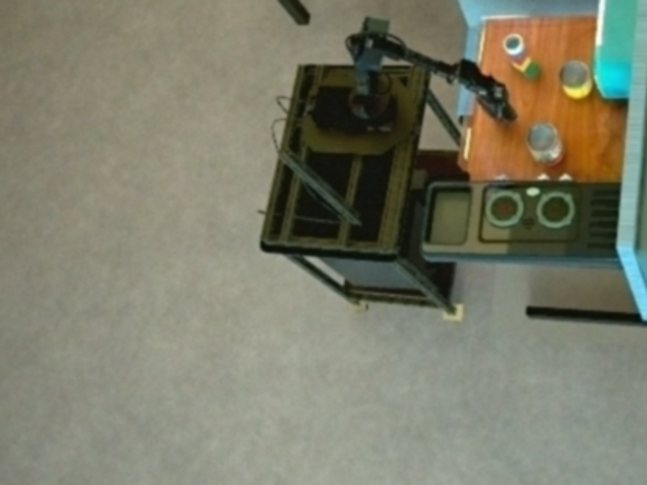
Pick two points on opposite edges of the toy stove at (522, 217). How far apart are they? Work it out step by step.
True size ≈ 18.2 cm
Opposite edges: (521, 263), (523, 181)
Apparent size = √((523 − 521)² + (263 − 181)²) = 82 px
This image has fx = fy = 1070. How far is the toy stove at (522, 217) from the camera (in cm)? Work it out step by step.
Distance from the camera = focal length × true size / apparent size = 1070 × 18.2 / 82 = 237.5 cm
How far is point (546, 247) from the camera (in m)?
2.269
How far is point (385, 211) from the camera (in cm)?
246.2
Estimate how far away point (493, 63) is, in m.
2.510
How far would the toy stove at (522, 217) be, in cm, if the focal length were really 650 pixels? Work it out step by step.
Distance from the camera = focal length × true size / apparent size = 650 × 18.2 / 82 = 144.3 cm
